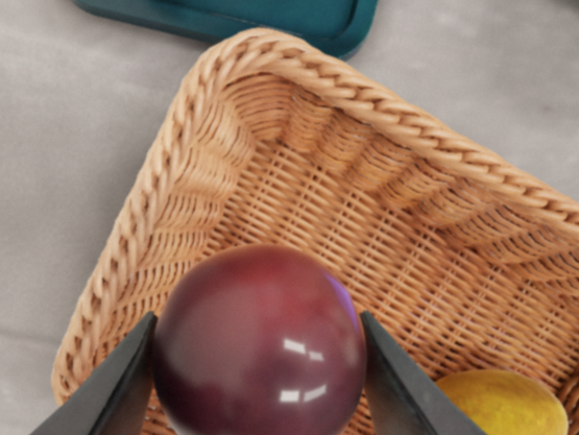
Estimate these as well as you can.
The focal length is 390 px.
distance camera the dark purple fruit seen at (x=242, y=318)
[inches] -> ~3.5 in
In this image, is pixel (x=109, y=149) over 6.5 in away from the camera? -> yes
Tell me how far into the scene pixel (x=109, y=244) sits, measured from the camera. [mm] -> ~155 mm
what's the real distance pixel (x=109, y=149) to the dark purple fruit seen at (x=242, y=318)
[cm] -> ~16.3 cm
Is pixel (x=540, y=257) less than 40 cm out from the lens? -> yes
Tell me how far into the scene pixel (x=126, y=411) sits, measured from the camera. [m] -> ~0.092 m
